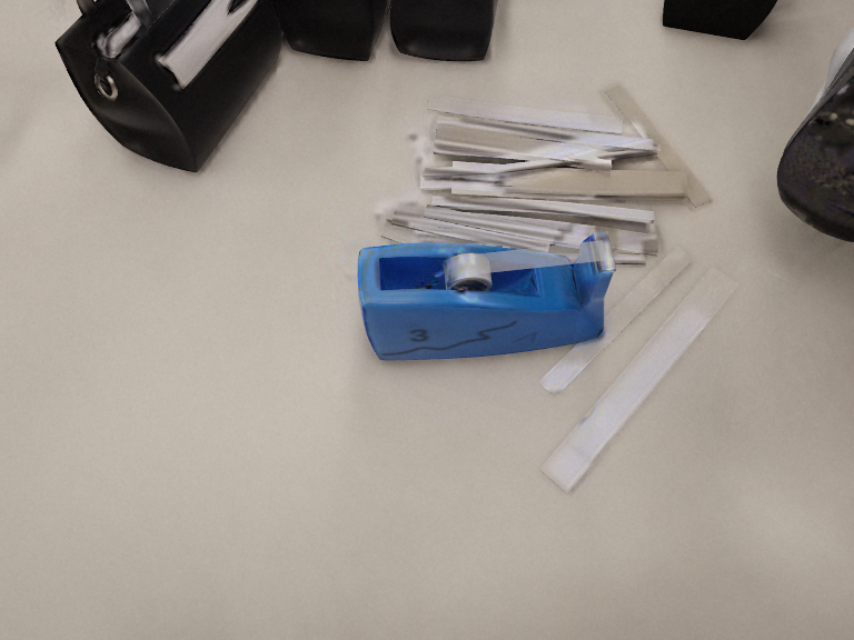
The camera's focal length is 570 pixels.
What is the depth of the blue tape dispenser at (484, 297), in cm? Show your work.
Actual span ≈ 19.7 cm
Endpoints: (359, 305), (606, 290)
Span in pixels = √((606 - 359)² + (305 - 290)²) = 247 px
Distance from the camera = focal length · actual span / span in pixels = 570 · 19.7 / 247 = 45.5 cm
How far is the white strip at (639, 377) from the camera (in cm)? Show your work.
Actual span ≈ 2.9 cm
Endpoints: (627, 367), (653, 389)
Span in pixels = √((653 - 627)² + (389 - 367)²) = 34 px
Distance from the camera = focal length · actual span / span in pixels = 570 · 2.9 / 34 = 48.6 cm
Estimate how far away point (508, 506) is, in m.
0.48
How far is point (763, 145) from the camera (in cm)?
60.6
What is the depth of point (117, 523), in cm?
48.5
